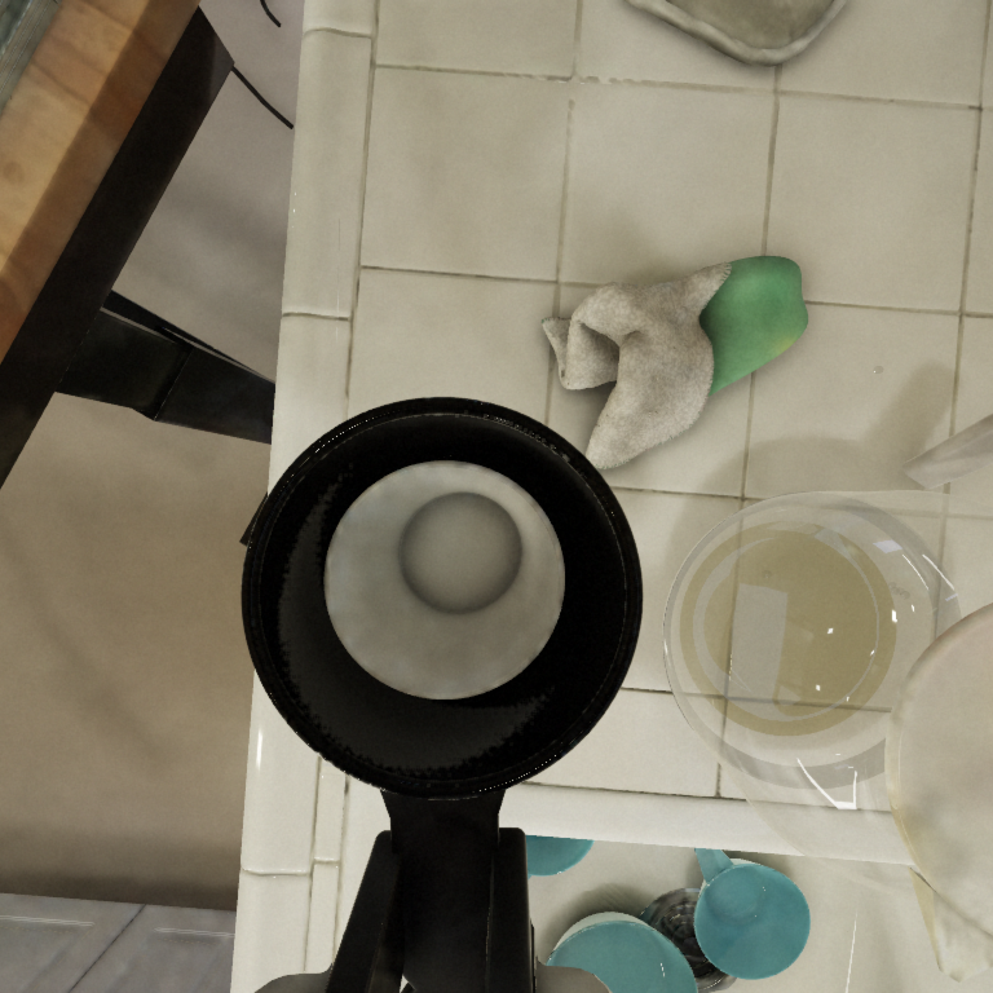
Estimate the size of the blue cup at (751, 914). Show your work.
Actual span ~ 10.4 cm
Opposite edges: (750, 979), (752, 862)
Span in the image = sqrt((752 - 750)**2 + (979 - 862)**2) = 117 px
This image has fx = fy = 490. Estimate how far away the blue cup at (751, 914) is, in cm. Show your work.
Depth = focal length * actual span / span in the image = 490 * 10.4 / 117 = 43.6 cm
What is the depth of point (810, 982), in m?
0.464
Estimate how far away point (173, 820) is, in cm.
120.5
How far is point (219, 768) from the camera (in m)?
1.202
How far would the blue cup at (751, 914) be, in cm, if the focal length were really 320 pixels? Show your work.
Depth = focal length * actual span / span in the image = 320 * 10.4 / 117 = 28.4 cm
